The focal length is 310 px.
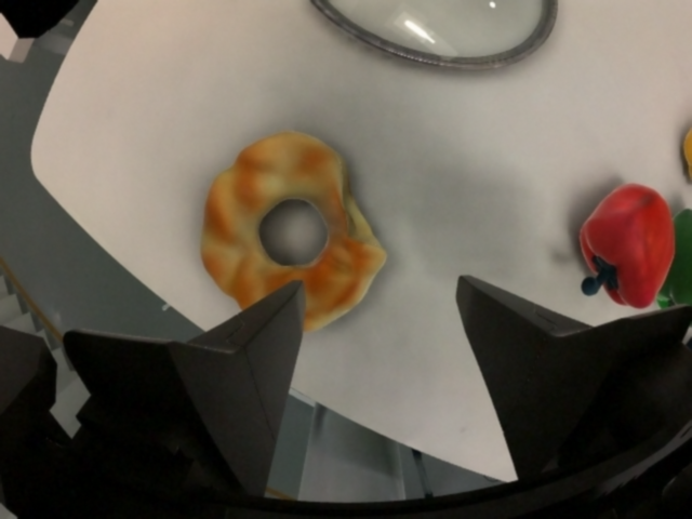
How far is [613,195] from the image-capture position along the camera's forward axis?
5.34 inches

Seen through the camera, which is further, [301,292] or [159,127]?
[159,127]

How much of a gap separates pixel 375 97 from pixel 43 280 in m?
1.812

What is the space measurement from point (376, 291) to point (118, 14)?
27.9cm

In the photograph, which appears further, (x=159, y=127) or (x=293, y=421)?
(x=293, y=421)

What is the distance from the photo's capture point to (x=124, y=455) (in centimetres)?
3.6

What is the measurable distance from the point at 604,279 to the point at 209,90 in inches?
10.08

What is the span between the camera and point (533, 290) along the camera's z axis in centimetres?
17.4

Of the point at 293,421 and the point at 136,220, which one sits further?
the point at 293,421

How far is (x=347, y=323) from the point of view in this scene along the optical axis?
0.183 meters

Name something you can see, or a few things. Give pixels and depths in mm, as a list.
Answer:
- donut (277, 155): 134 mm
- red bell pepper (637, 263): 107 mm

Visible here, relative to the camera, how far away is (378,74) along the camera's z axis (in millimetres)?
145

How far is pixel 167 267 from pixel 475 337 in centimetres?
18.2

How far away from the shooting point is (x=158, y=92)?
149mm

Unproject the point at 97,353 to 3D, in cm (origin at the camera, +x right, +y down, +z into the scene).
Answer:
(-4.1, 1.6, 3.8)

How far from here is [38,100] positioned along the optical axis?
2.601ft

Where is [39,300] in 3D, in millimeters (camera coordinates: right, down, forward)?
(-1670, 221, 1062)

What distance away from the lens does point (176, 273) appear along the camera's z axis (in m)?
0.179
